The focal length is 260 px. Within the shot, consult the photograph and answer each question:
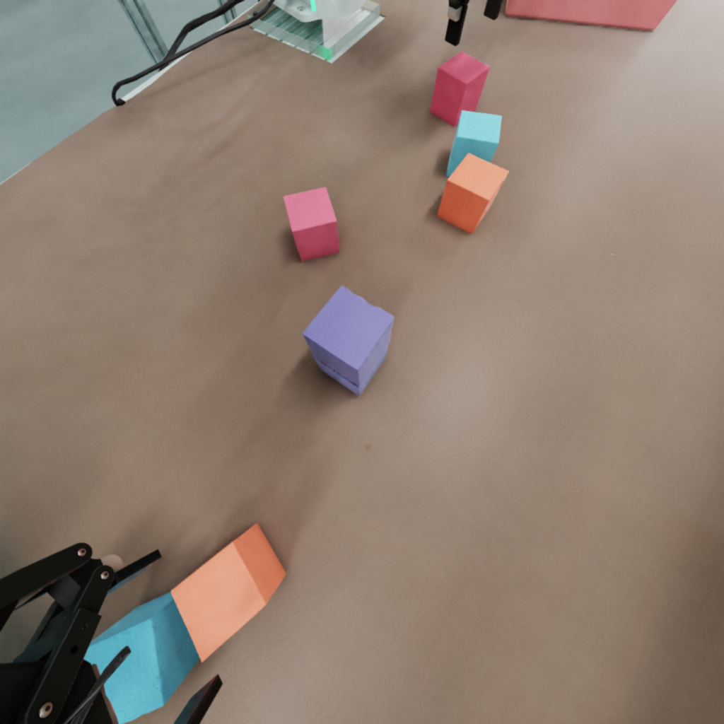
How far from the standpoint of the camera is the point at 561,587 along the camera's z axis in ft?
0.883

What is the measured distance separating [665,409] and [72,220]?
887 millimetres

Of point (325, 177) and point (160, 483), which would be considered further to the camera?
point (325, 177)

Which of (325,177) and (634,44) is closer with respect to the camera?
(325,177)

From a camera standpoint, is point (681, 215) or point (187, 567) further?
point (681, 215)

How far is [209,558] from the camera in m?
0.281

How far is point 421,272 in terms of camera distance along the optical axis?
38.1 cm

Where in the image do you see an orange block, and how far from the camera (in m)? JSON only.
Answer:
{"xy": [208, 599], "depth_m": 0.222}

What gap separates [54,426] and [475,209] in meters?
0.613

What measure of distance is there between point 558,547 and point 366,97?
75.7 cm

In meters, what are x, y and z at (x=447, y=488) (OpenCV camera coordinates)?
(0.098, 0.144, 0.297)

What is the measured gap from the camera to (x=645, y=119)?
1.532 ft

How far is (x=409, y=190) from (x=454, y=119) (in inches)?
6.76

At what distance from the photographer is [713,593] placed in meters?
0.266

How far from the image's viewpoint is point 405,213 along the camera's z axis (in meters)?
0.413

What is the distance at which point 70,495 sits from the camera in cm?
30.0

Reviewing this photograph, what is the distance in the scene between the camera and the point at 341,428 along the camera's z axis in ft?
1.044

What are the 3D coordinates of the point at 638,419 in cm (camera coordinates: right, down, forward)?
(33.5, 7.0, 31.7)
